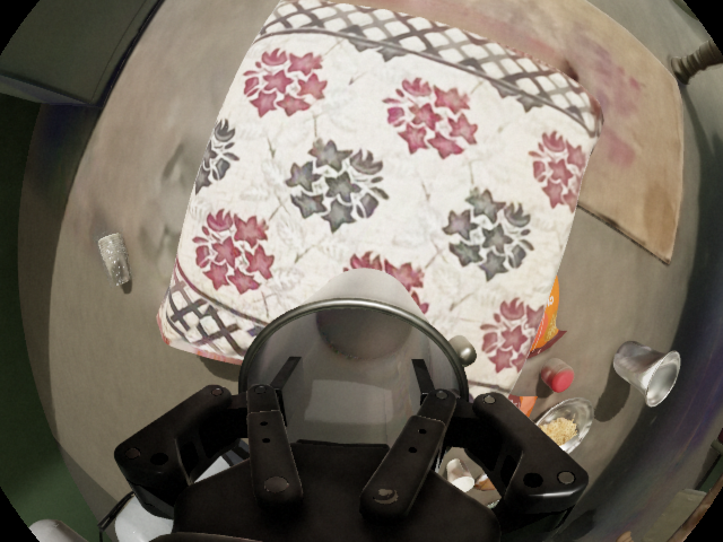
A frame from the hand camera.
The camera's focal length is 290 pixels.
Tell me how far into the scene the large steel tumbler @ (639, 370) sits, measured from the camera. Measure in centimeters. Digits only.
34.9
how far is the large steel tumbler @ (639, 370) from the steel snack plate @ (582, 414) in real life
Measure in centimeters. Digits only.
17.0
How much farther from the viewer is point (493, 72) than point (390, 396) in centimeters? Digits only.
6.1
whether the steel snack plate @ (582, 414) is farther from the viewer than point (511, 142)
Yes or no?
Yes.
